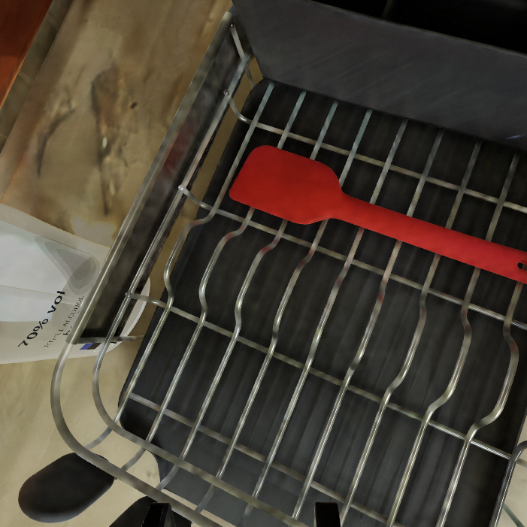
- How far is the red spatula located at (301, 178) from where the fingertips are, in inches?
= 9.5
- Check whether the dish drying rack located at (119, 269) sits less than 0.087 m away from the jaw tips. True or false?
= false
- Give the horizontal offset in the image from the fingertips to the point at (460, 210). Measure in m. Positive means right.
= 0.155
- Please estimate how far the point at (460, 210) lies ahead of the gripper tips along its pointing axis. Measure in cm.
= 22.4
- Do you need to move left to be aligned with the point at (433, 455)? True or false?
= false
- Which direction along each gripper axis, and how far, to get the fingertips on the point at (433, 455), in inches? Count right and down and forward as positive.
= [4.9, 4.6, 5.8]
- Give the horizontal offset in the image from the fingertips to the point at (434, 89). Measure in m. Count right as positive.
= 0.113
